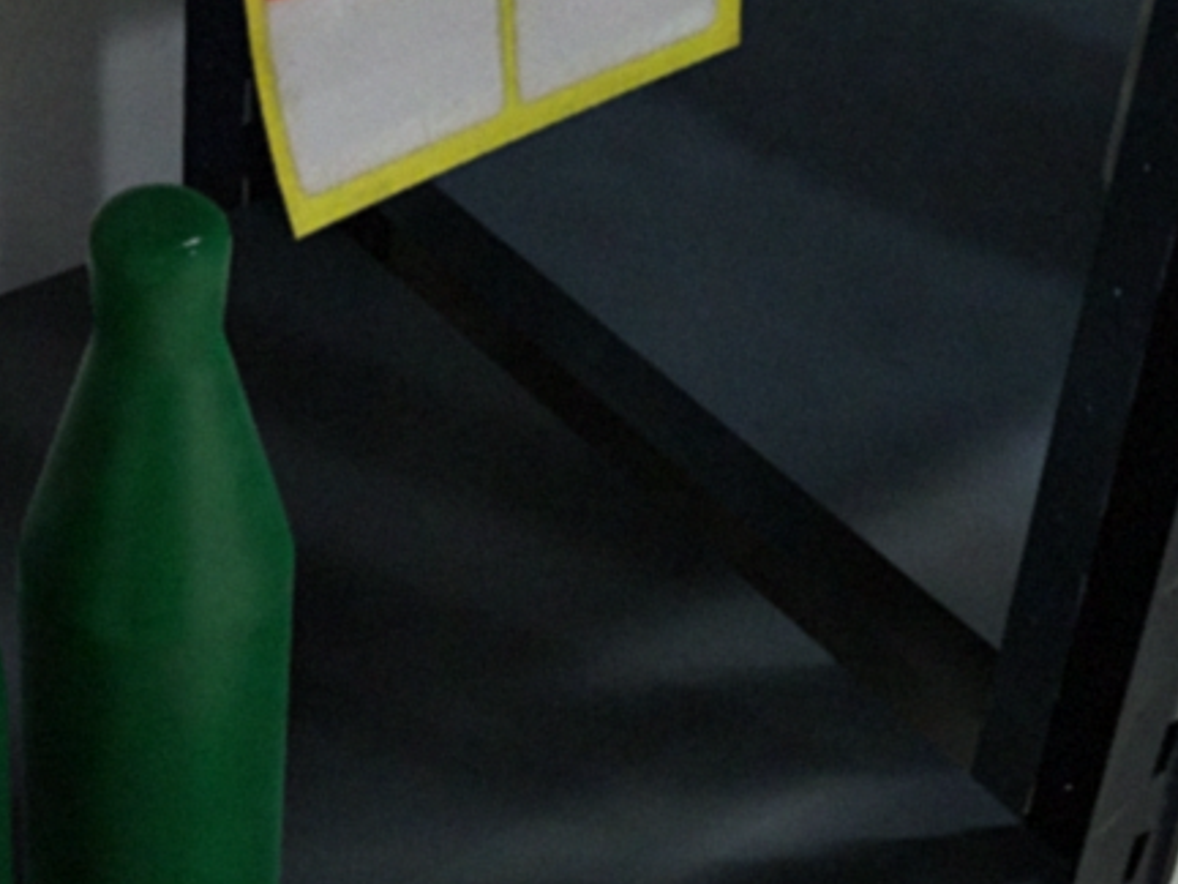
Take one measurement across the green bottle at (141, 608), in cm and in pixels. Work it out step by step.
Real span ≈ 5.9 cm
Edge pixels: (16, 608), (291, 608)
Span in pixels = 291 − 16 = 275 px
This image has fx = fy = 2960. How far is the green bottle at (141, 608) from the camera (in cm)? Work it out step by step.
Depth = focal length × real span ÷ span in pixels = 2960 × 5.9 ÷ 275 = 63.5 cm
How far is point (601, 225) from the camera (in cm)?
98.1
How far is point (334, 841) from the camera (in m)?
0.751
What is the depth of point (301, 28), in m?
0.381
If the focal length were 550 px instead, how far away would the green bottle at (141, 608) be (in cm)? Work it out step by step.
Depth = focal length × real span ÷ span in pixels = 550 × 5.9 ÷ 275 = 11.8 cm
